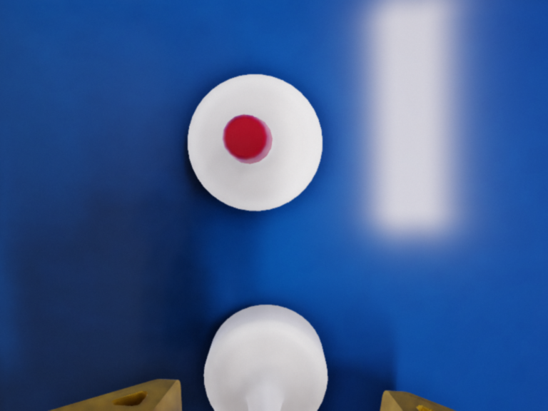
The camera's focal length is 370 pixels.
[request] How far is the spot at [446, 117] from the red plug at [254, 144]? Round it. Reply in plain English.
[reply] Estimated: 6 cm.
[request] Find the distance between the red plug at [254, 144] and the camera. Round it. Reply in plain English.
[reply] Depth: 6 cm.
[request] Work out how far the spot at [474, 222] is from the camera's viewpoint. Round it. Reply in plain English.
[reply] Estimated at 10 cm.
